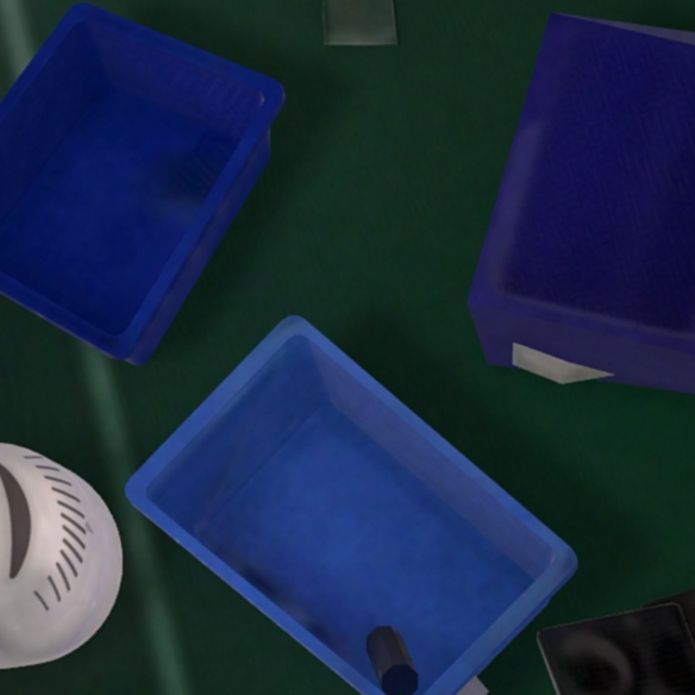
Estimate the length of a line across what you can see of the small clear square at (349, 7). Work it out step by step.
True size ≈ 2.8 cm
Edges: (322, 9), (392, 5)
Size in pixels = √((392 − 322)² + (9 − 5)²) = 70 px
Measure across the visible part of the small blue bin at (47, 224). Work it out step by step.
True size ≈ 12.0 cm
Edges: (21, 305), (180, 40)
Size in pixels = √((180 − 21)² + (305 − 40)²) = 309 px
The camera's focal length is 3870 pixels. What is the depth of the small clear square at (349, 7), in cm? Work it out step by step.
Distance = focal length × true size / size in pixels = 3870 × 2.8 / 70 = 154.8 cm
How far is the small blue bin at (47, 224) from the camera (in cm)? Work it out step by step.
Distance = focal length × true size / size in pixels = 3870 × 12.0 / 309 = 150.3 cm
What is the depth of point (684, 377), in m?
1.42
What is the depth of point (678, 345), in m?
1.39
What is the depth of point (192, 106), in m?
1.50
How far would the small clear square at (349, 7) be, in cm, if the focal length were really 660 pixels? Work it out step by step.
Distance = focal length × true size / size in pixels = 660 × 2.8 / 70 = 26.4 cm
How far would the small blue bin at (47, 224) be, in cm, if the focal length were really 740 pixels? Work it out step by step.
Distance = focal length × true size / size in pixels = 740 × 12.0 / 309 = 28.7 cm
